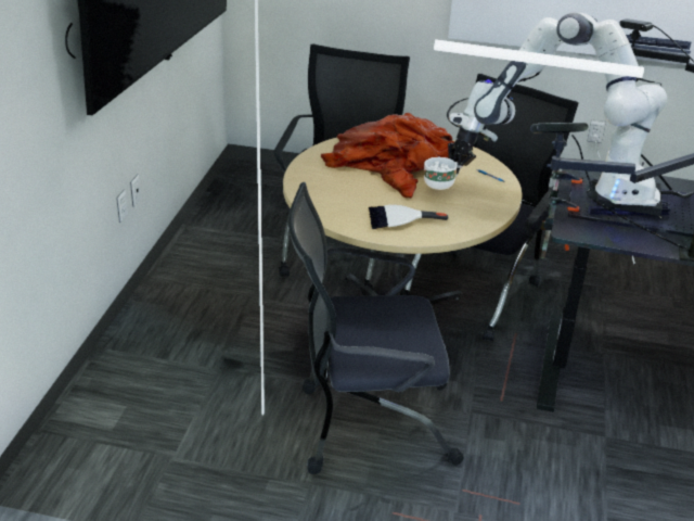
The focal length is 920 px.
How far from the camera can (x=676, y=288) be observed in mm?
4260

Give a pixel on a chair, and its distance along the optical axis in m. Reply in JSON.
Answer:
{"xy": [358, 342], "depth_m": 3.168}

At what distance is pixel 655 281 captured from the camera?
4299 mm

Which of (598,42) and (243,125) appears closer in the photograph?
(598,42)

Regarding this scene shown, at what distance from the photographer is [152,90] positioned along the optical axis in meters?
3.977

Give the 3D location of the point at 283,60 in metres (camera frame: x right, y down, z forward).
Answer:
(-0.328, -1.035, 4.783)

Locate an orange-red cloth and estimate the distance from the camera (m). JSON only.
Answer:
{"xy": [363, 143], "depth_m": 3.638}

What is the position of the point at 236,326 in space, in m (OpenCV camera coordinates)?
(-0.464, 0.276, 3.895)

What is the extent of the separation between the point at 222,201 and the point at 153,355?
1.263 m

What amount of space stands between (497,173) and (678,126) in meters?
1.375

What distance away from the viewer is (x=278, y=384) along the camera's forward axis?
3595 millimetres

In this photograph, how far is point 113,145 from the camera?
367.4 centimetres

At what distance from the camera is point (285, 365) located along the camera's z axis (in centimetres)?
369.5

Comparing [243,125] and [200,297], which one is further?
[243,125]

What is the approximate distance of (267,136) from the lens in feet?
16.541

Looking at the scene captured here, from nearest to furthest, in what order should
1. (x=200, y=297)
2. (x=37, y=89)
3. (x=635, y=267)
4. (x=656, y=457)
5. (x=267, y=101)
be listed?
1. (x=37, y=89)
2. (x=656, y=457)
3. (x=200, y=297)
4. (x=635, y=267)
5. (x=267, y=101)

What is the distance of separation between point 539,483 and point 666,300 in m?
1.370

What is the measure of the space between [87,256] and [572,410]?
196.1 centimetres

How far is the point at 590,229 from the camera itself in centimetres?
317.9
